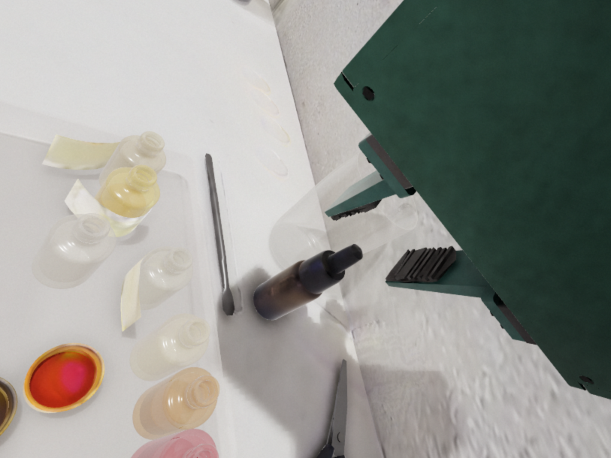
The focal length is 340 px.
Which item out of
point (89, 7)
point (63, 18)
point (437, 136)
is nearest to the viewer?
point (437, 136)

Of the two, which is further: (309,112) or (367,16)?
(309,112)

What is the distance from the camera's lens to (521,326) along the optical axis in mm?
126

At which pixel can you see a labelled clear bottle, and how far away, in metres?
(90, 157), 0.206 metres

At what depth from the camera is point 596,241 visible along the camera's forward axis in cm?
7.4

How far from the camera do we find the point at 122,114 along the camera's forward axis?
0.839ft

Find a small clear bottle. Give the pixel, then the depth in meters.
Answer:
(60, 265), 0.163 meters

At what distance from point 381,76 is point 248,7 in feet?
1.59

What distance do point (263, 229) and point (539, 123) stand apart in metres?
0.24

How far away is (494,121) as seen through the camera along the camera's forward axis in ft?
0.24

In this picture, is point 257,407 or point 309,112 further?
point 309,112

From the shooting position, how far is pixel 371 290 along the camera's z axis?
295 mm

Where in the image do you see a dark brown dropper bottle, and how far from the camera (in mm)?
[266,299], 242 mm

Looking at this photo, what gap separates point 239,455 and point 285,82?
1.318 ft

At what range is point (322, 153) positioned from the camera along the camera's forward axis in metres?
0.38

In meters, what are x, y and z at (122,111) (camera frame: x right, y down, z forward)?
(-0.128, -0.086, 0.257)

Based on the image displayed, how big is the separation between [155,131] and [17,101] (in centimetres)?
7.5

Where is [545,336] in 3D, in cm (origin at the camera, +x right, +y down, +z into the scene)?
(8.8, 3.9, 11.5)

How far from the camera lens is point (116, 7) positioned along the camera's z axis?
30.1 cm

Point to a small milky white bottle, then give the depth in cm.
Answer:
[151,354], 17.0 cm

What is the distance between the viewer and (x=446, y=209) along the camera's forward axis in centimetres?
10.5
